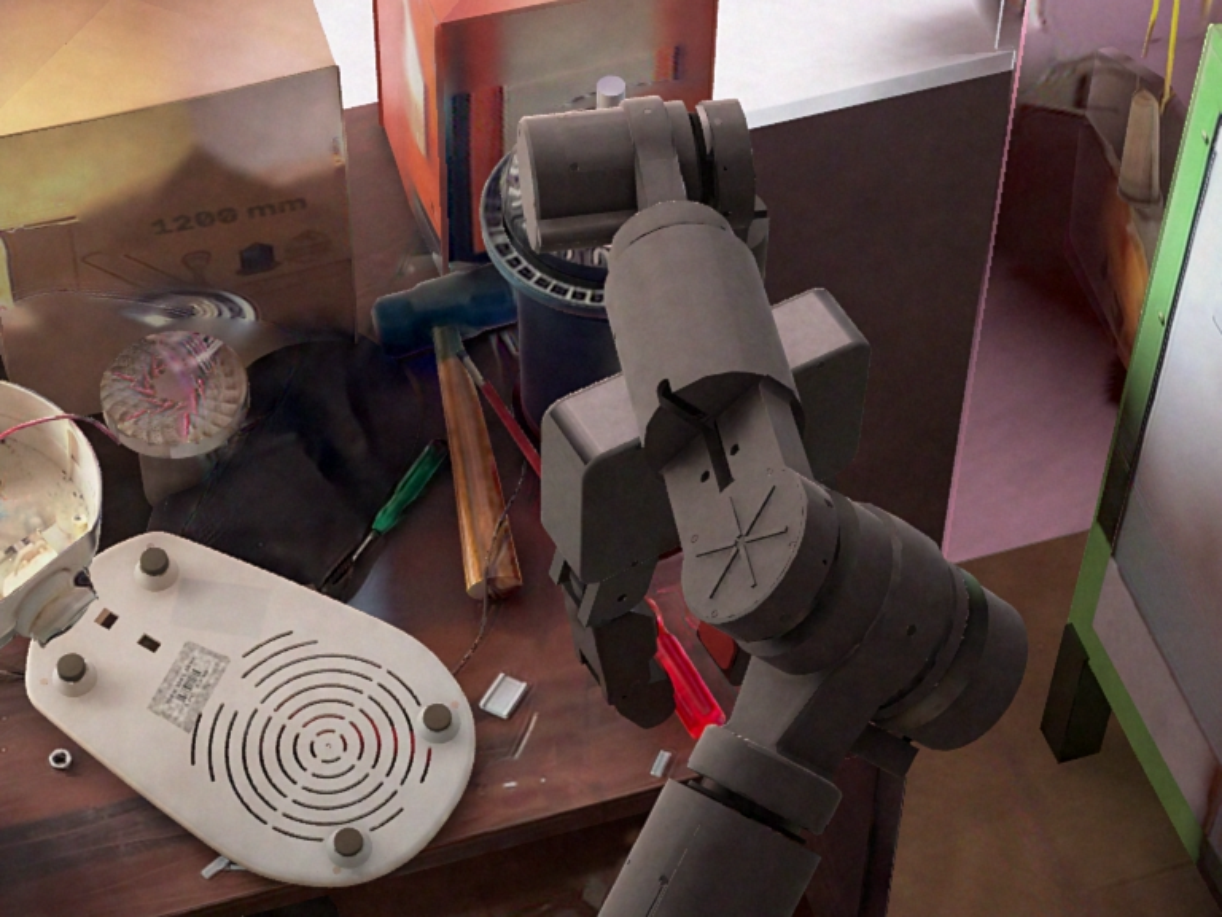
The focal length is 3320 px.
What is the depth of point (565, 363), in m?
2.013
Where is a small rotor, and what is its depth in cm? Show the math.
Pixel: (190, 411)
Opposite edges: (144, 337), (216, 469)
Size in pixels = √((216 − 144)² + (469 − 337)²) = 150 px
Physical size ≈ 9.2 cm
Depth = focal length × physical size ÷ size in pixels = 3320 × 9.2 ÷ 150 = 203.6 cm
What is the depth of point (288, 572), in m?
2.017
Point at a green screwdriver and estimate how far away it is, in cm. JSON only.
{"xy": [431, 459], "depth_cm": 208.3}
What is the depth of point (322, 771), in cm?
192.9
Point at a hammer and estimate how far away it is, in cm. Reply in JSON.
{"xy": [419, 319], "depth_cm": 212.3}
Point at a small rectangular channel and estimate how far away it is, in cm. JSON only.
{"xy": [492, 702], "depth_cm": 197.9}
